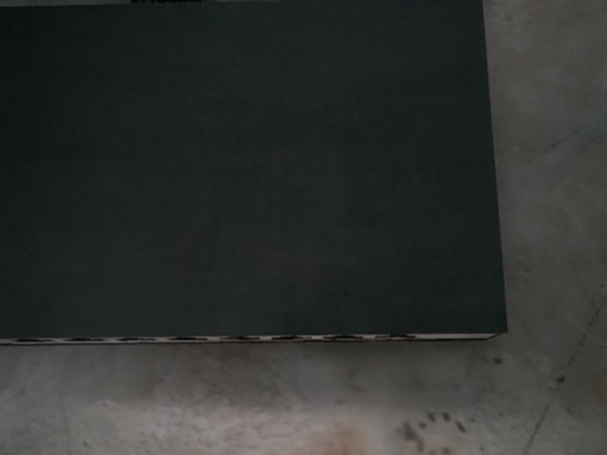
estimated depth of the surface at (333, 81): 203 mm
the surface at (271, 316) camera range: 187 mm
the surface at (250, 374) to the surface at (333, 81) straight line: 91 mm
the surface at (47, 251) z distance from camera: 193 mm
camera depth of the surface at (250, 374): 210 mm
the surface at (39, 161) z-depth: 199 mm
